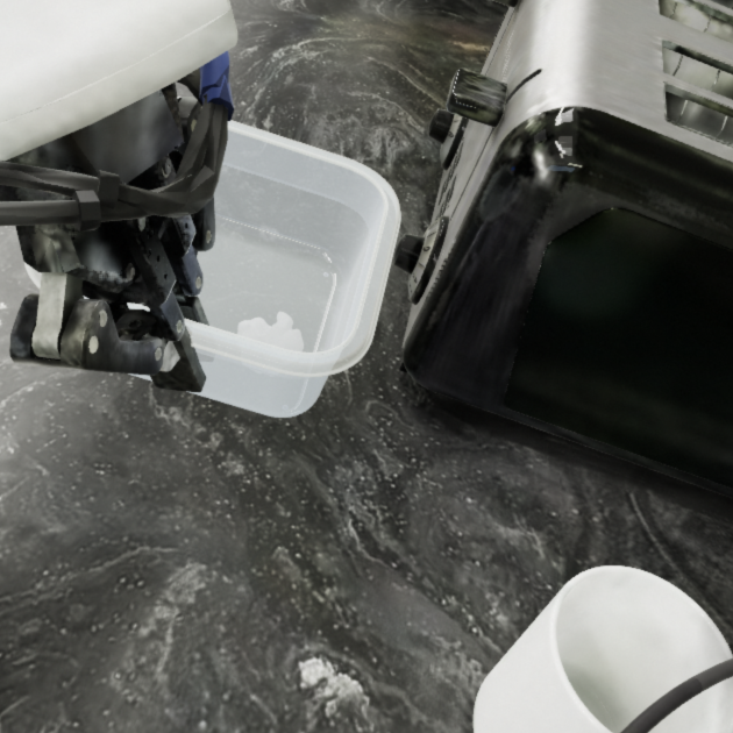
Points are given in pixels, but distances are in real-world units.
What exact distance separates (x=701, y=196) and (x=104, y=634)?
31.2 centimetres

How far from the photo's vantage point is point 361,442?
0.505 meters

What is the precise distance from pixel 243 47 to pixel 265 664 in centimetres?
49.0

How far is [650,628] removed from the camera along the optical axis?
1.309 ft

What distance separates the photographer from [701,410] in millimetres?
491

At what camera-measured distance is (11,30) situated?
7.99 inches

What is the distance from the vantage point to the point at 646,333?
46.4 centimetres

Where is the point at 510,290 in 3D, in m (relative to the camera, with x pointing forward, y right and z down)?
(0.463, 0.069, -0.036)

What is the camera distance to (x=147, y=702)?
1.255 feet

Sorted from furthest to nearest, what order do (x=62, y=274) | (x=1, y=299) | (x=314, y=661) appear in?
(x=1, y=299) → (x=314, y=661) → (x=62, y=274)

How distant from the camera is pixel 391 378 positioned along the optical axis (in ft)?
1.782

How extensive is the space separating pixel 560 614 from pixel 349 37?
0.543 metres

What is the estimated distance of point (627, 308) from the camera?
456 millimetres

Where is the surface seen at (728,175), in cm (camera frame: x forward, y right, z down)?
(41.9, 15.7, -8.3)

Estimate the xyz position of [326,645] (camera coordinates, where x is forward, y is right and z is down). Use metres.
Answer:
(0.422, -0.018, 0.122)

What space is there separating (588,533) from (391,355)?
0.483 feet

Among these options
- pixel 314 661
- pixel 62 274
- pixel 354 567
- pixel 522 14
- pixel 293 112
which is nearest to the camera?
pixel 62 274

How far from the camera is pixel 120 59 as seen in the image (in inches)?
8.16

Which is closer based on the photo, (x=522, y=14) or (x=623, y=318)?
(x=623, y=318)

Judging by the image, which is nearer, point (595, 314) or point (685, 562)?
point (595, 314)

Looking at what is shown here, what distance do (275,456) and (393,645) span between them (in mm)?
111

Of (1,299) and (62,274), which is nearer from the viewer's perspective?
(62,274)

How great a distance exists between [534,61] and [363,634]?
0.284 metres
